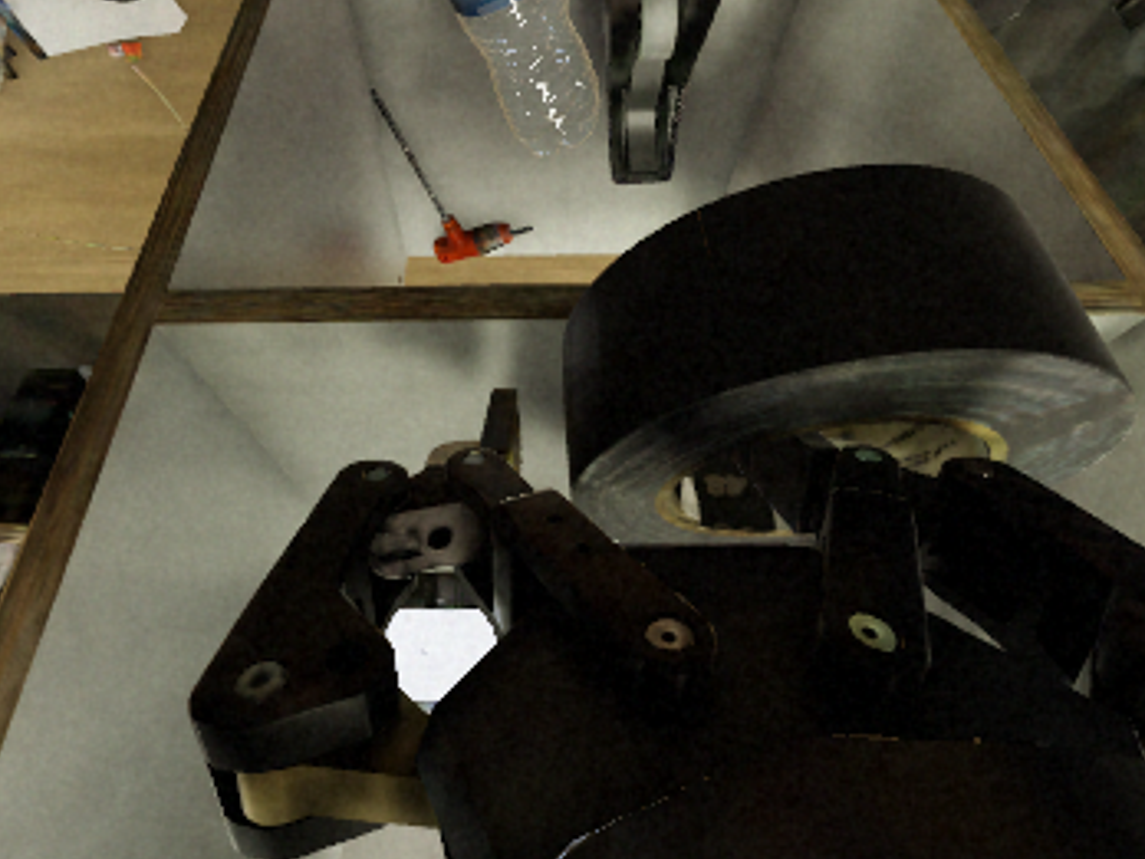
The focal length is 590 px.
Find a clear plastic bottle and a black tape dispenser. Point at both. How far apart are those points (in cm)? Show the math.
Clear plastic bottle: at (557, 100), depth ≈ 36.8 cm
Black tape dispenser: at (649, 44), depth ≈ 33.6 cm
Gap across the image ≈ 5.2 cm
Depth gap = 36.8 - 33.6 = 3.2 cm
Total distance = √(gap across the image² + depth gap²) = √(5.2² + 3.2²) = 6.1 cm
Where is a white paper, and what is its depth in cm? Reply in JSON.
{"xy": [44, 21], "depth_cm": 67.3}
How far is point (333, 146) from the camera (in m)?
0.34
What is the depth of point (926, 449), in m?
0.17
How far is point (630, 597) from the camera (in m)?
0.08
